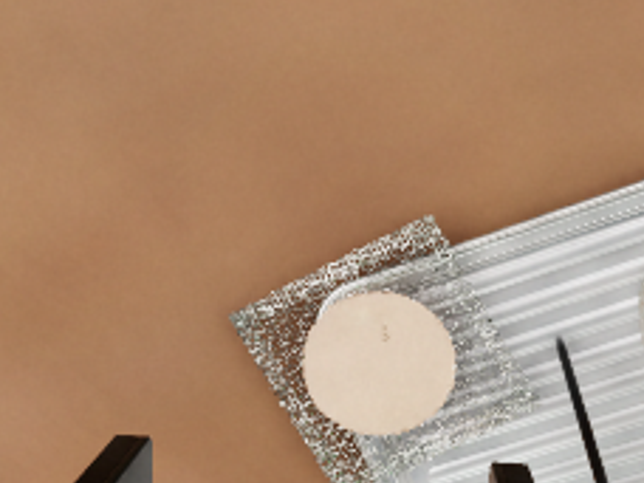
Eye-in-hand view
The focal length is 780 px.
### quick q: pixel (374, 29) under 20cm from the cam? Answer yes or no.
no

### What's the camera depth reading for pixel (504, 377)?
roughly 42.8cm

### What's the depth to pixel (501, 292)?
roughly 41.8cm

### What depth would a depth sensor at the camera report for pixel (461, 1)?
roughly 39.1cm

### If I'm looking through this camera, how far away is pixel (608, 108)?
roughly 39.4cm

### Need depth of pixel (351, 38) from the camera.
roughly 40.1cm

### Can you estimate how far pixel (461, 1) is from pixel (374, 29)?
roughly 4.6cm

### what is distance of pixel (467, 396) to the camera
roughly 41.7cm

